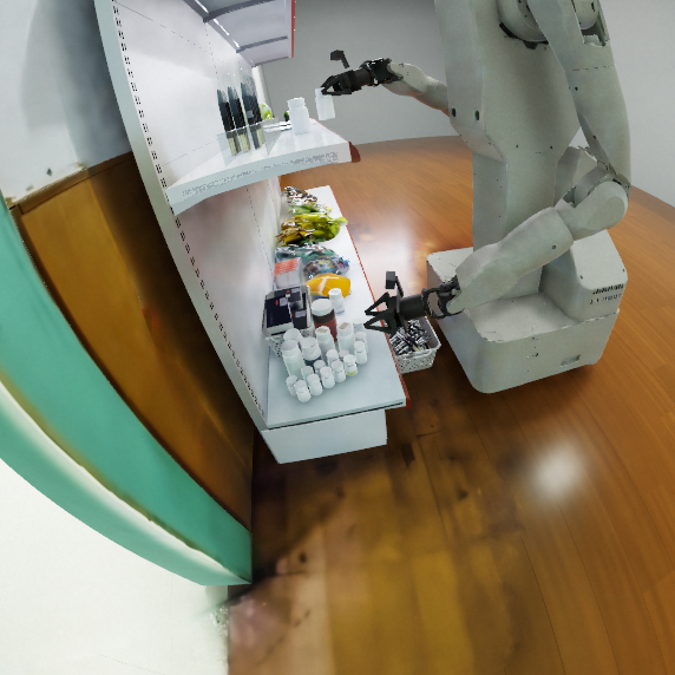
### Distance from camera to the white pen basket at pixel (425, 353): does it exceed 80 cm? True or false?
true

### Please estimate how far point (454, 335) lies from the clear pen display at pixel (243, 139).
78.4 cm

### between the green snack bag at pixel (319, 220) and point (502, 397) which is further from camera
the green snack bag at pixel (319, 220)

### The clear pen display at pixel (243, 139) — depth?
43.0 cm

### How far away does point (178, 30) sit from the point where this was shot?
48.4 cm

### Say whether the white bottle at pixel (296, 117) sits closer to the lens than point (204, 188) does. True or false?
false

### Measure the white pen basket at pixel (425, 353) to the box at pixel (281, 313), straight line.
44.8 cm

